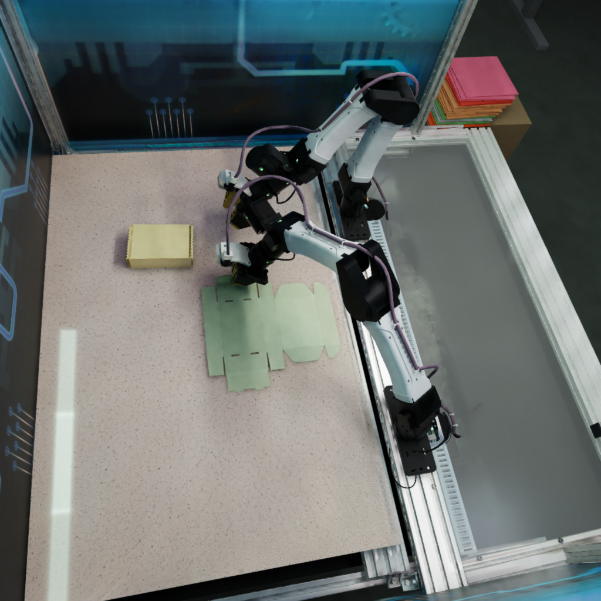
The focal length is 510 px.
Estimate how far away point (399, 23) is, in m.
1.31
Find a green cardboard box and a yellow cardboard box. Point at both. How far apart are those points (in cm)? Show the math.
Green cardboard box: at (305, 335), depth ≈ 124.0 cm
Yellow cardboard box: at (155, 244), depth ≈ 126.5 cm
Gap across the image ≈ 42.9 cm
Depth gap = 126.5 − 124.0 = 2.5 cm
Straight-line distance = √(gap across the image² + depth gap²) = √(42.9² + 2.5²) = 43.0 cm
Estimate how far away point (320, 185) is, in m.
1.58
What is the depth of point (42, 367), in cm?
112.7
